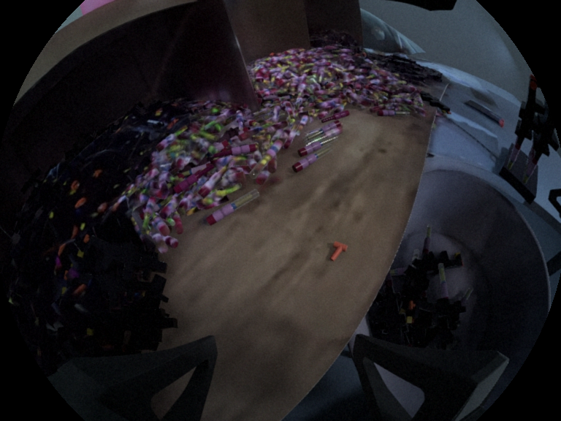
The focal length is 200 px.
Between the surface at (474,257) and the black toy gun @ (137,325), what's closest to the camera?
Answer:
The black toy gun @ (137,325).
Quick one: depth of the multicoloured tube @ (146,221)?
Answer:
18.9 cm.
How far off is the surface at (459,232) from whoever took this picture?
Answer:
25.3 cm.
